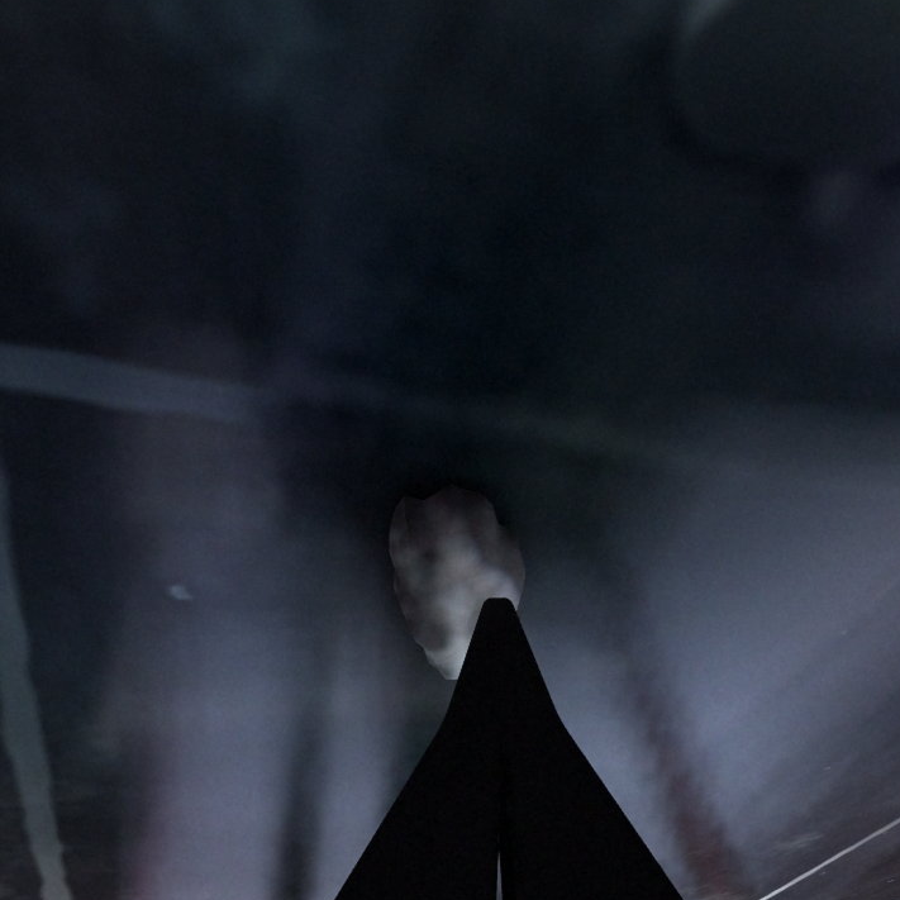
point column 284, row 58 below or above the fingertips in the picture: above
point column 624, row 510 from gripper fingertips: 1.4 inches
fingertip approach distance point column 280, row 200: 0.4 inches
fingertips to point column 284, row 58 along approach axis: 0.4 inches
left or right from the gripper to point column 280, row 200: left
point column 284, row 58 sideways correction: 1.0 inches to the left
